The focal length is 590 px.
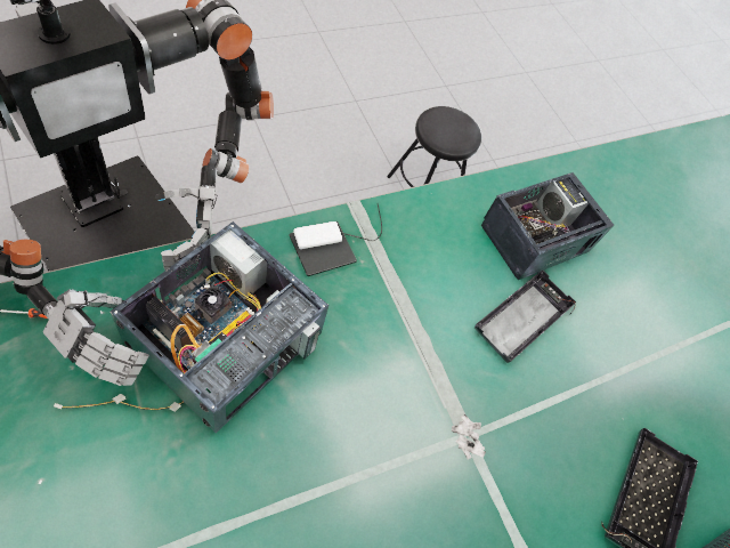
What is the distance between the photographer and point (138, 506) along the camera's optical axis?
1.418 metres

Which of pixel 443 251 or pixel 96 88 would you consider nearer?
pixel 96 88

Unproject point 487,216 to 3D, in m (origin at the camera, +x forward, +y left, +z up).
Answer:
(2.003, -0.419, 0.197)

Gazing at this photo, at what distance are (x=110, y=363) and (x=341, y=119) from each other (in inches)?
85.70

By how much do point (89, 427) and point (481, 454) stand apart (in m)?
1.042

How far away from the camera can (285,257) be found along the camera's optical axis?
6.057 feet

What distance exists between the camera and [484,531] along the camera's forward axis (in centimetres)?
153.5

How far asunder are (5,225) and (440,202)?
6.238 feet

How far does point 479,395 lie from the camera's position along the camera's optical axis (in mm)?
1728

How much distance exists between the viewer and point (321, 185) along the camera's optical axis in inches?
117.63

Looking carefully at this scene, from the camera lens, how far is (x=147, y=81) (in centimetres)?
161.1

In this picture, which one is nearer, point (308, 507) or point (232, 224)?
point (308, 507)

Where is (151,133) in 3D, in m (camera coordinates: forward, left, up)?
(2.960, 1.080, 0.711)

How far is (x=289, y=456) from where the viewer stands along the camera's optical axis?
154.2 cm

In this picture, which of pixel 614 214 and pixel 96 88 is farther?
pixel 614 214

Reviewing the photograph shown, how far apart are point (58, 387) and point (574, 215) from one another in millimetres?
1681

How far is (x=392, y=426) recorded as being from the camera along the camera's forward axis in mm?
1633
